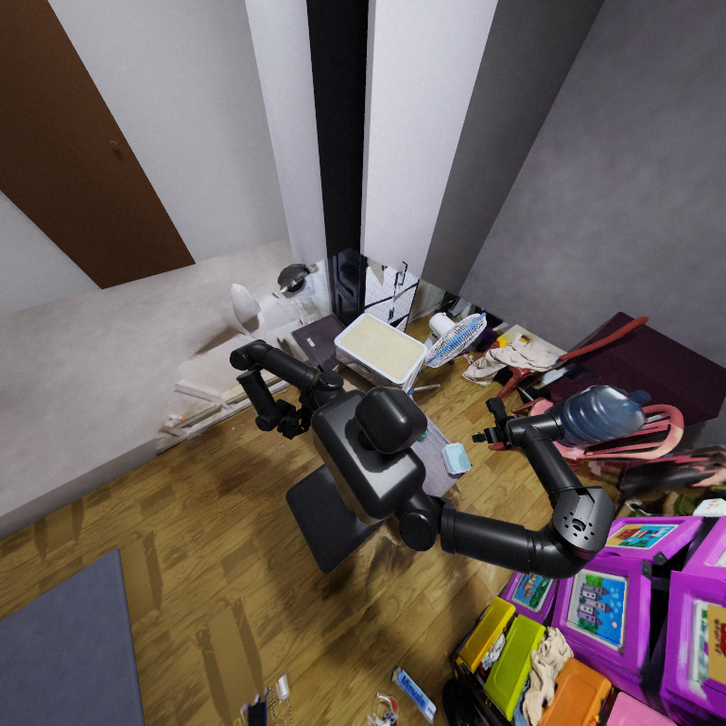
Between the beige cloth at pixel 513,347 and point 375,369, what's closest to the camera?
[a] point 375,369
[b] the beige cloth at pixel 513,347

[a] point 375,369

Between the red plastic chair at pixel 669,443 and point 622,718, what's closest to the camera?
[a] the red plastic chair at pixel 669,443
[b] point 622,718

[b] point 622,718

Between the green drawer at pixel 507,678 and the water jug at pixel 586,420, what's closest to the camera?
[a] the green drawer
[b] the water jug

[a] the green drawer

